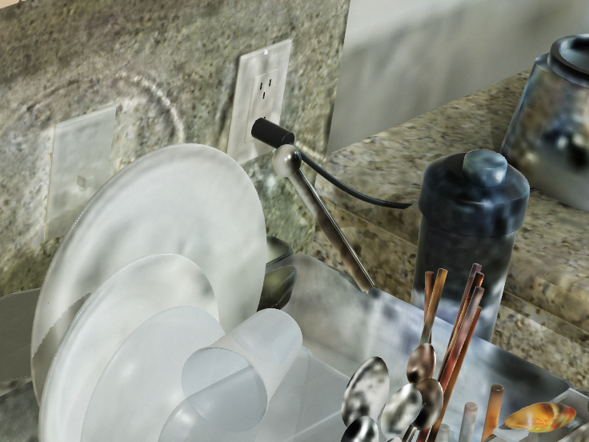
Work out how far the point at (56,180) is from the camera's viewpoint. (in m) About 2.62 m.
Can you estimate how far the point at (56,180) is from the translucent cylinder at (242,345) in m? Close to 0.33 m.
Determine whether the spoon at (428,413) is positioned at a distance of less than 5.6 m from the camera. True or false? True.
Find the depth of the translucent cylinder at (242,345). (in m) The depth is 2.36 m.
Estimate the camera's range to the point at (19,142). (in m) Approximately 2.57 m.
How far from the point at (19,142) is the spoon at (428,413) in m? 0.42 m or so.
distance camera the point at (490,88)
(in m) It's roughly 3.15 m from the lens.
